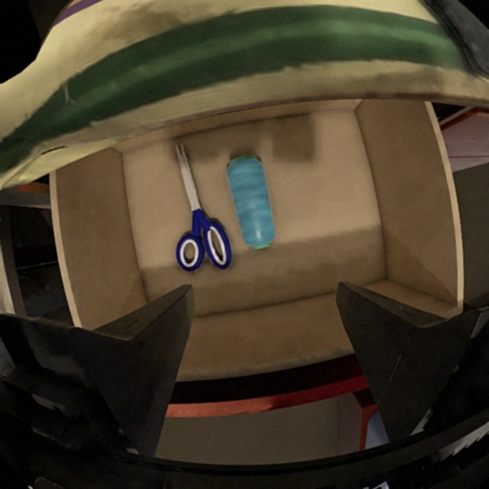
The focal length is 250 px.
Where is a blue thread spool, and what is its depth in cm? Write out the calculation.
Position in the image: (250, 175)
Opposite edges: (242, 156), (260, 248)
Span in pixels = √((260 - 242)² + (248 - 156)²) = 94 px
Actual span ≈ 12.1 cm
Depth = focal length · actual span / span in pixels = 250 · 12.1 / 94 = 32.2 cm
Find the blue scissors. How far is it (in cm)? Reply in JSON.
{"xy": [197, 221], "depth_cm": 34.7}
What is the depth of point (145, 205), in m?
0.36
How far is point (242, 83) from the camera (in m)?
0.09
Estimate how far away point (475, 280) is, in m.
0.89
